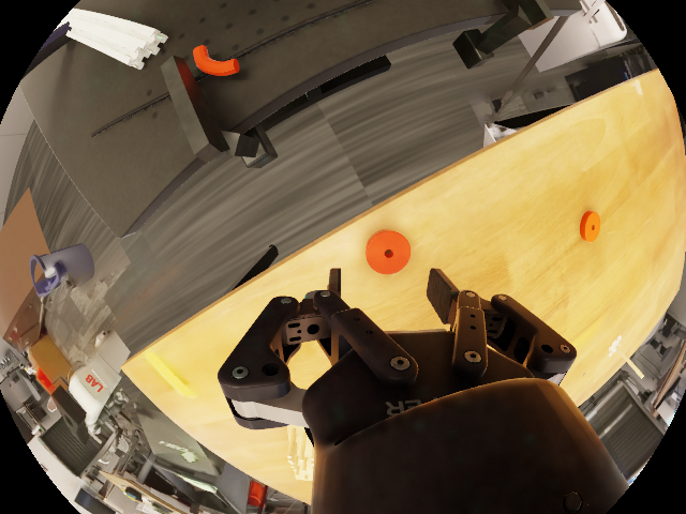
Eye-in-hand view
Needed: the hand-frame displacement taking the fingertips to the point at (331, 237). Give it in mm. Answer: left 37, up 18 and forward 41
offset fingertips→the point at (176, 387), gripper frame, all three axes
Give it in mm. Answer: left 263, down 193 and forward 37
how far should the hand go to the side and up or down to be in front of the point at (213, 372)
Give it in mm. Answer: left 183 and down 145
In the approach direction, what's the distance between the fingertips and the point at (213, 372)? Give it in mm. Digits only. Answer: 38
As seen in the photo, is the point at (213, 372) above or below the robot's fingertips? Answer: below
